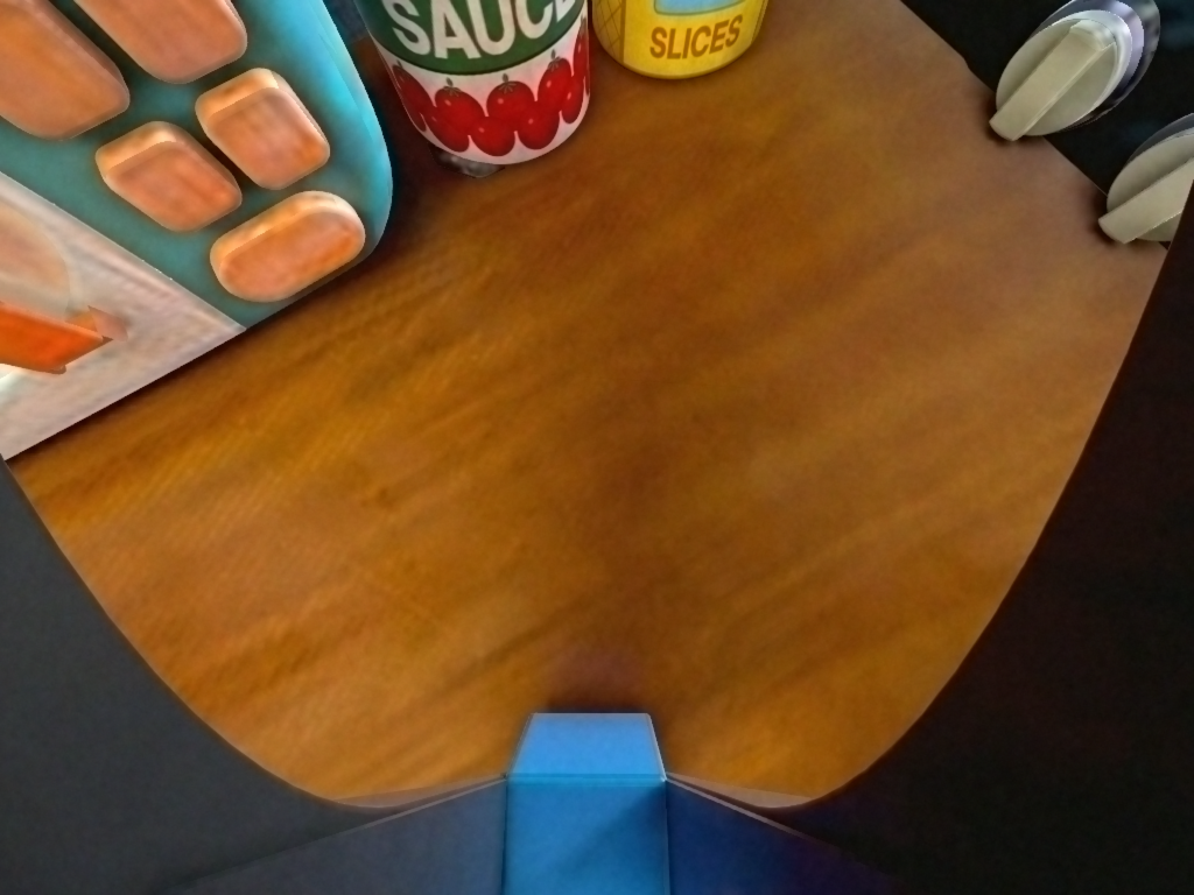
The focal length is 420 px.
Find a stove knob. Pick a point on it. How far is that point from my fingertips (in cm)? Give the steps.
Where the fingertips would meet: pixel (582, 793), depth ≈ 8.9 cm
Stove knob: pixel (1074, 63), depth ≈ 12.0 cm
Ahead = object depth − fingertip depth = 12.0 − 8.9 = 3.1 cm
Right of the fingertips ≈ 14.0 cm
Down from the fingertips ≈ -18.4 cm
Distance = √(ahead² + right² + down²) = √(3.1² + 14.0² + (-18.4)²) = 23.3 cm
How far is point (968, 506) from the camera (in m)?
0.12
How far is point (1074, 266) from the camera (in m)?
0.13
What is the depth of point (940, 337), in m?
0.13
